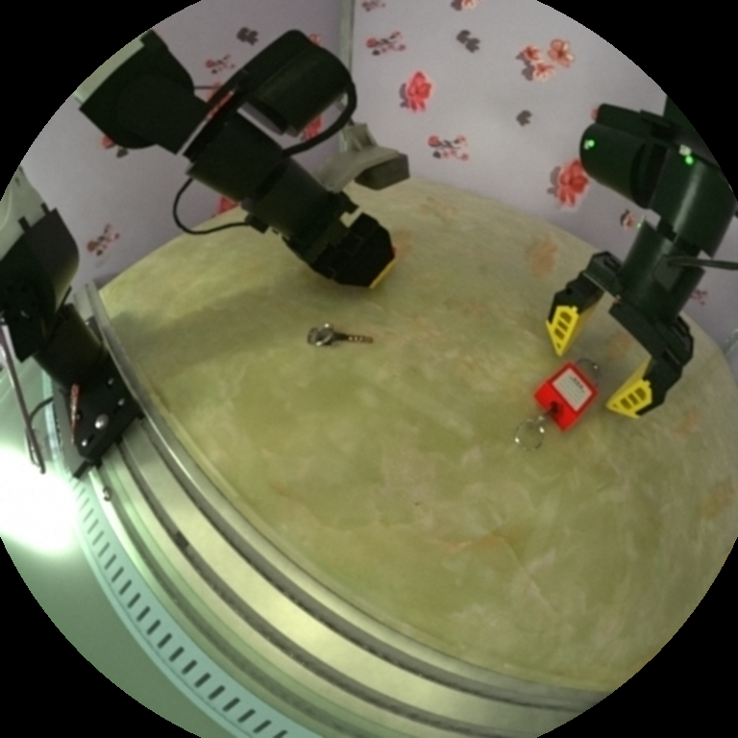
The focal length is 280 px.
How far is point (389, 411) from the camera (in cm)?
18.2
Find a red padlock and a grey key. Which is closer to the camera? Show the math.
Red padlock: pixel (569, 397), depth ~ 16.8 cm
Grey key: pixel (326, 340), depth ~ 20.6 cm
Compare the depths: 16.8 < 20.6
Closer: red padlock
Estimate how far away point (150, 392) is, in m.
0.182
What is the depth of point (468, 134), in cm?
45.9
